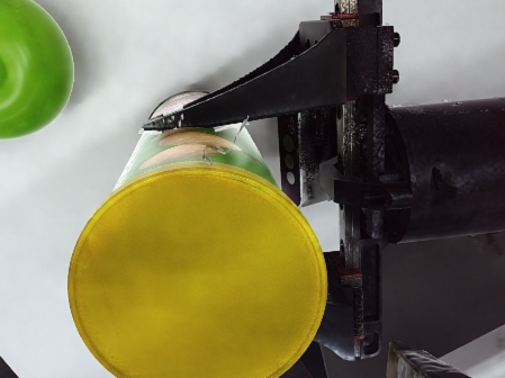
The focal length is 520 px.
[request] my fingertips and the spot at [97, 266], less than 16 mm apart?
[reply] No.
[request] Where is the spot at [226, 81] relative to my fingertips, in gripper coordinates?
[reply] Right: 20 mm, then up: 50 mm, then forward: 232 mm.
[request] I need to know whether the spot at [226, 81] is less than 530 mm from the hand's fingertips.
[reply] Yes.
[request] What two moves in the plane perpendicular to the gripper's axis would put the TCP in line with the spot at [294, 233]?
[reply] Right: 27 mm, then up: 22 mm.
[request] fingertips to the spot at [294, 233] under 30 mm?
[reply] No.
